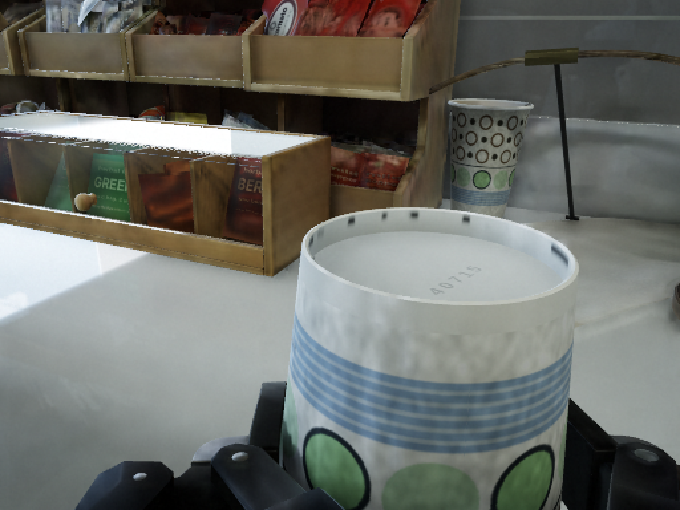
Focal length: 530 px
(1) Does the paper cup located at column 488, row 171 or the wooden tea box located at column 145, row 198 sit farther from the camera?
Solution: the paper cup
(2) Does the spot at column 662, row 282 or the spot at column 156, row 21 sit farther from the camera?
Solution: the spot at column 156, row 21
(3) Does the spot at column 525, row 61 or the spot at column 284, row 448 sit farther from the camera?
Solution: the spot at column 525, row 61
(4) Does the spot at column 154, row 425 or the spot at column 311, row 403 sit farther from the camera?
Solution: the spot at column 154, row 425
